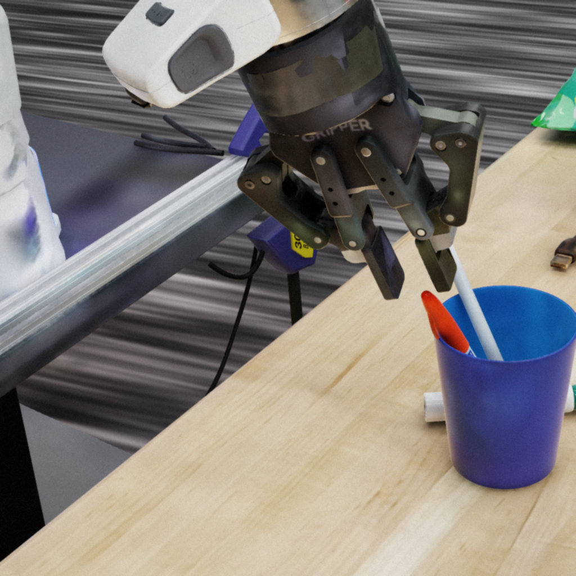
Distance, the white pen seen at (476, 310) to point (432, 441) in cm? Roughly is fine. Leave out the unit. 10
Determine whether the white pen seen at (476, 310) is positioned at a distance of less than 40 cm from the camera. No
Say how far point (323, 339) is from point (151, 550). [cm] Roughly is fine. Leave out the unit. 23
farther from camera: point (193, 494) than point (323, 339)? No
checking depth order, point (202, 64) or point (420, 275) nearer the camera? point (202, 64)
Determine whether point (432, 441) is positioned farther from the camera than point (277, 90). Yes
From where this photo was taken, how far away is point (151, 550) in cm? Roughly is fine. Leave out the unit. 77
